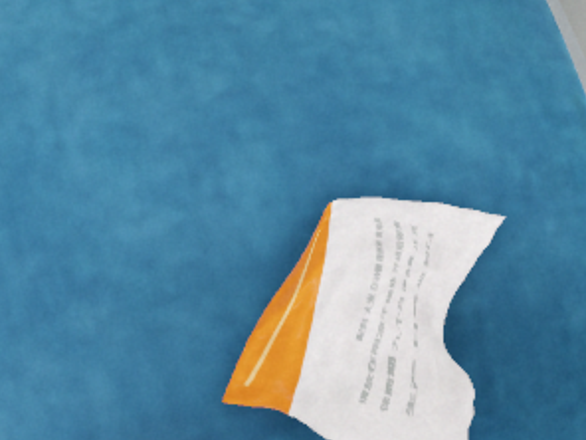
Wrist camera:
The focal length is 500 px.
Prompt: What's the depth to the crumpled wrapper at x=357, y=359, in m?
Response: 0.169 m

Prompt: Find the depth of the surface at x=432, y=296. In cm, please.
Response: 18.1 cm

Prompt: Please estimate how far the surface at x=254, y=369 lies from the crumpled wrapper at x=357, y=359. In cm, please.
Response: 4.3 cm

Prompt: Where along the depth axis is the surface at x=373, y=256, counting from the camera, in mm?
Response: 179 mm

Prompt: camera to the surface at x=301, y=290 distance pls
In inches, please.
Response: 7.2 in

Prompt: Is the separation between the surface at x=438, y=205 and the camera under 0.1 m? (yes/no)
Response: no

